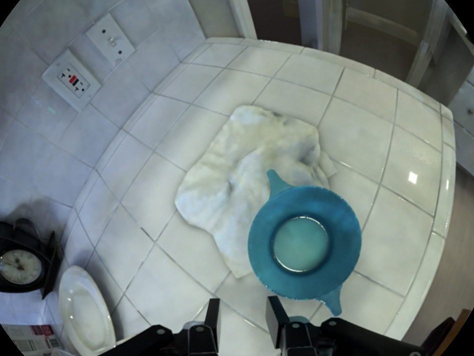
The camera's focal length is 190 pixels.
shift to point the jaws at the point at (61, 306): Left: 38.2 centimeters / down: 17.3 centimeters.
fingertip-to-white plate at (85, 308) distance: 34.9 centimeters.
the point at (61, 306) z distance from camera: 21.9 centimeters.
